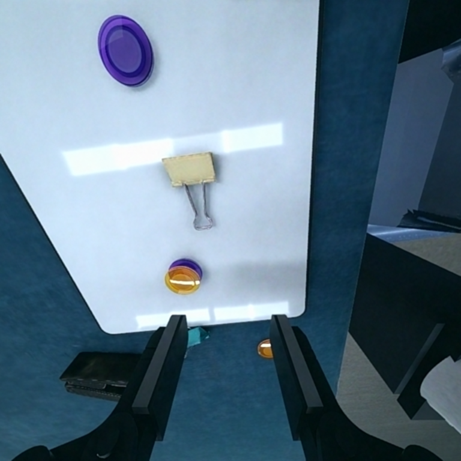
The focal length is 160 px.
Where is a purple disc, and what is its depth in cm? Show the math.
Location: (127, 47)
Edges: (102, 62), (148, 39)
Size in pixels = √((148 − 102)² + (62 − 39)²) = 51 px
Real size ≈ 3.0 cm
Depth = focal length × real size / size in pixels = 160 × 3.0 / 51 = 9.4 cm
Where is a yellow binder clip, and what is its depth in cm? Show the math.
Location: (179, 168)
Edges: (186, 154), (197, 230)
Size in pixels = √((197 − 186)² + (230 − 154)²) = 77 px
Real size ≈ 5.5 cm
Depth = focal length × real size / size in pixels = 160 × 5.5 / 77 = 11.4 cm
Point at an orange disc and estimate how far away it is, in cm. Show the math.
Location: (177, 280)
Edges: (164, 280), (200, 280)
Size in pixels = 200 − 164 = 36 px
Real size ≈ 3.1 cm
Depth = focal length × real size / size in pixels = 160 × 3.1 / 36 = 13.8 cm
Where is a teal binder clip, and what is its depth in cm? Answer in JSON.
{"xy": [196, 339], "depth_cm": 16.4}
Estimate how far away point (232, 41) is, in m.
0.09
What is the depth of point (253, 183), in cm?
12.2
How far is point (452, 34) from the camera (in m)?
0.25
